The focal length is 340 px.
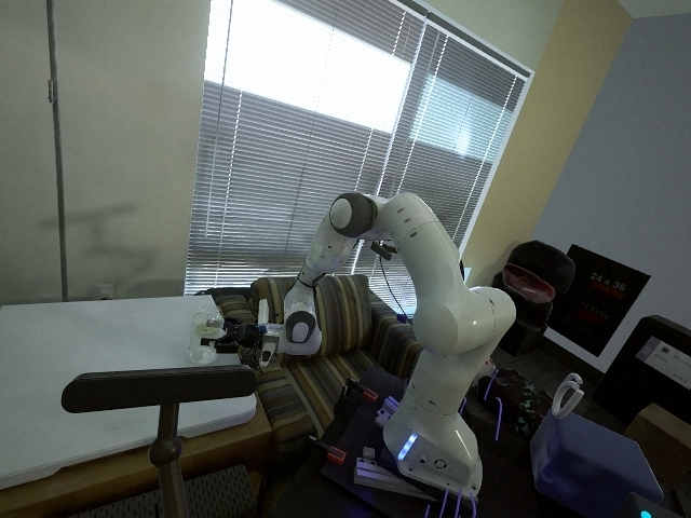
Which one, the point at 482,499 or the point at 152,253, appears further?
the point at 152,253

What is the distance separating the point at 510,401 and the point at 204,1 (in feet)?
8.11

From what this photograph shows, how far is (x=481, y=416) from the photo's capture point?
211.0 cm

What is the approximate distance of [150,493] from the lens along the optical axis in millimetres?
701

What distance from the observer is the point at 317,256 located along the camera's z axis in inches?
34.89

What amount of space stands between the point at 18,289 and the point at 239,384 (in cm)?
153.0

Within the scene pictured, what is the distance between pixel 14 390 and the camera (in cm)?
77.3

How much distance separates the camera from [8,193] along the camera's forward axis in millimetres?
1207

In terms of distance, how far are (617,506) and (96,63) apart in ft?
6.41

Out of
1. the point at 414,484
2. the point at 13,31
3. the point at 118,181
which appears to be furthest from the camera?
the point at 118,181

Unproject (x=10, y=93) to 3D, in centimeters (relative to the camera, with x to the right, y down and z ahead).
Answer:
(-109.6, -54.2, 110.6)

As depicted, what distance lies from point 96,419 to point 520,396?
6.963 ft

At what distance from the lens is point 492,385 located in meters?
2.10

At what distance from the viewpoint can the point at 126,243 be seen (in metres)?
1.47

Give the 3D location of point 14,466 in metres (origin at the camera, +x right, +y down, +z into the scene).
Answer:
(-0.621, 0.390, 0.634)

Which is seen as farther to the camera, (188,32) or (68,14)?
(188,32)

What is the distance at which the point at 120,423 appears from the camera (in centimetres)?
76.3
